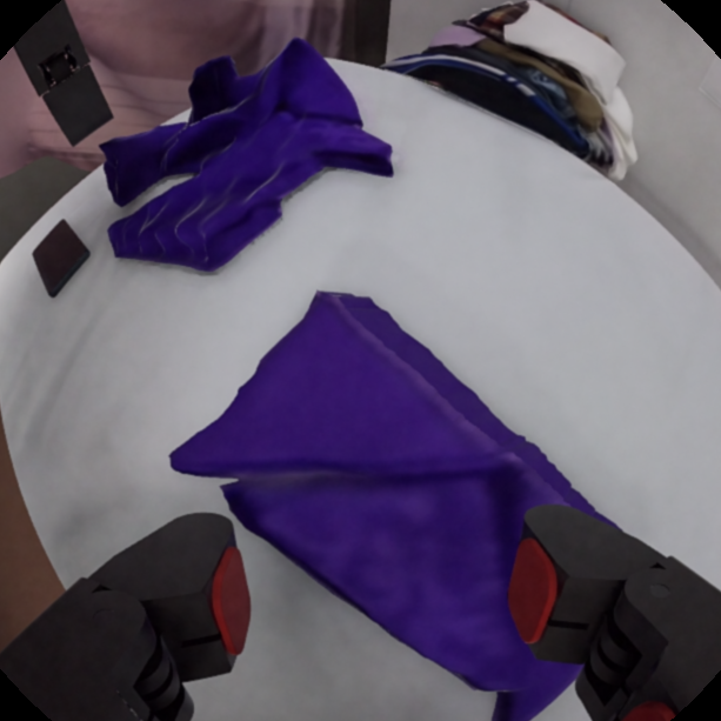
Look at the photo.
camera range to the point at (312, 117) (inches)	12
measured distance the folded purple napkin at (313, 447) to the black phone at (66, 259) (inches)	15
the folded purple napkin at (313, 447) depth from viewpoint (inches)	7
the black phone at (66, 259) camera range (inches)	10
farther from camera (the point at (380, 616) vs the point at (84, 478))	point at (84, 478)
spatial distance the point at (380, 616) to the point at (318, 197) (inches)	13
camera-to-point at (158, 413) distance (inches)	8
